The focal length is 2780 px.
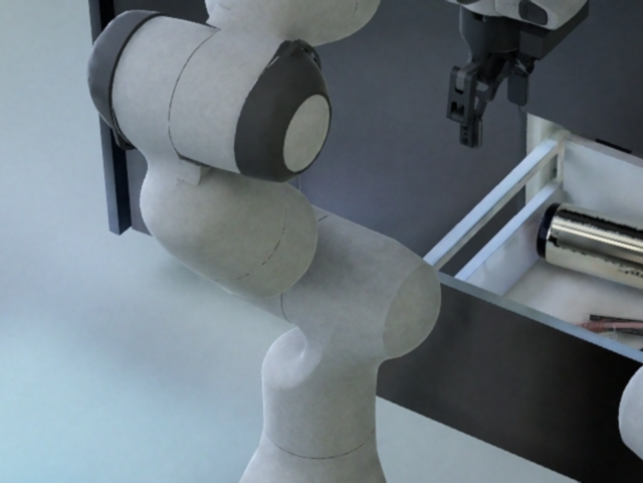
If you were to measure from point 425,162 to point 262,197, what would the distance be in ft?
2.954

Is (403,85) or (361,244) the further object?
(403,85)

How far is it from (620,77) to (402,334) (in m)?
0.599

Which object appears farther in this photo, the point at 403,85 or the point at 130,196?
the point at 130,196

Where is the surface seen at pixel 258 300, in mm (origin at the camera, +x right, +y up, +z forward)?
(-59, -55, 2594)

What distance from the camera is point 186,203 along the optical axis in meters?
2.343

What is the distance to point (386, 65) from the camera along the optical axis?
3.219m

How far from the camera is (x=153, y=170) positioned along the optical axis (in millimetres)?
2369

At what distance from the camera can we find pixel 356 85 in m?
3.266

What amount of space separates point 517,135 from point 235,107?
0.934 metres

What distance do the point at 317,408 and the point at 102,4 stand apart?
94.4cm

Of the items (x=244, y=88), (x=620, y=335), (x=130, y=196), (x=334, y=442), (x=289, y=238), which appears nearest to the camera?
(x=244, y=88)

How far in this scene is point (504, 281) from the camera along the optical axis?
10.229ft

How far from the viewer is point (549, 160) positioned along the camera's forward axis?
3.142 meters

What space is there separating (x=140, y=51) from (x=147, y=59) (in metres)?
0.012

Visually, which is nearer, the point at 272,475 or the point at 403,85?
the point at 272,475

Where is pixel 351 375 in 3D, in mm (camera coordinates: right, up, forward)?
(28, -126, 2617)

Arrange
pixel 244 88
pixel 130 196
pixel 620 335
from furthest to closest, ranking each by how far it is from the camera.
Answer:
1. pixel 130 196
2. pixel 620 335
3. pixel 244 88

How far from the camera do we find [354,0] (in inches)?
93.91

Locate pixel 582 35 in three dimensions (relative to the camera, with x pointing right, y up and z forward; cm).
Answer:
(28.3, 22.3, 301.8)

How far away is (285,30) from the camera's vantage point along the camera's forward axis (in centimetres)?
232.3

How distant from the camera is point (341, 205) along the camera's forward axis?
11.149 ft

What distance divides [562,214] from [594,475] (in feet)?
1.093
